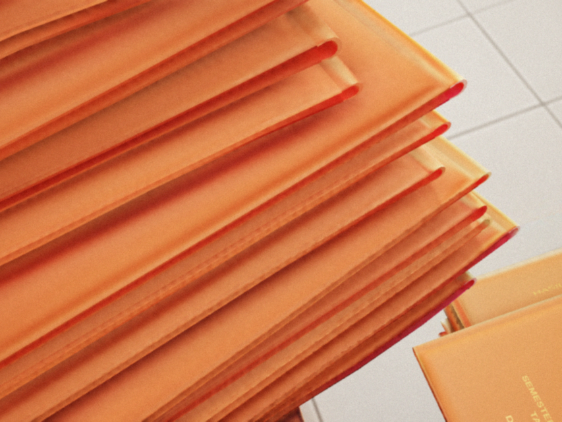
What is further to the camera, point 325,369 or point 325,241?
point 325,369

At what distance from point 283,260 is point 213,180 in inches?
1.55

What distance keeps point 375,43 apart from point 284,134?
0.043m

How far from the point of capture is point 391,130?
0.224 meters

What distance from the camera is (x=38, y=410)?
221mm

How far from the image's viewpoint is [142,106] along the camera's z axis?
0.625 feet

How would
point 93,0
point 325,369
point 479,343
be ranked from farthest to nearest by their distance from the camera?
point 479,343 → point 325,369 → point 93,0

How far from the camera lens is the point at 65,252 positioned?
0.676 ft

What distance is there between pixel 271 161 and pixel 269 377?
95 millimetres

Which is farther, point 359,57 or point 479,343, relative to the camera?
point 479,343

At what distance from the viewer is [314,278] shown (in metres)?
0.252

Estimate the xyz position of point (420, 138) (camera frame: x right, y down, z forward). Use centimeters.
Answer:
(4.2, -2.2, 23.8)

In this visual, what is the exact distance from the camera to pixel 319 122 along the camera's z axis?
0.219m

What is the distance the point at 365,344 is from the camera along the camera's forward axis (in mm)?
310

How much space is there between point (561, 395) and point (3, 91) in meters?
0.511

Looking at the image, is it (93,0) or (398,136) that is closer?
(93,0)

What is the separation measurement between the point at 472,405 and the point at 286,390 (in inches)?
13.33

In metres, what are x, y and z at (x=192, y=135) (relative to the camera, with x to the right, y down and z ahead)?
(-0.023, -0.020, 0.204)

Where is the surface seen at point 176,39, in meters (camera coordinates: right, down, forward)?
(-0.024, -0.039, 0.180)

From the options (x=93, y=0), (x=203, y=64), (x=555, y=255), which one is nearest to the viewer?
(x=93, y=0)

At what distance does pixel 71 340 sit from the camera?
0.214 metres

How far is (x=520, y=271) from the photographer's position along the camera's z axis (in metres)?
0.667

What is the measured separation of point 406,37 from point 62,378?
0.143 m
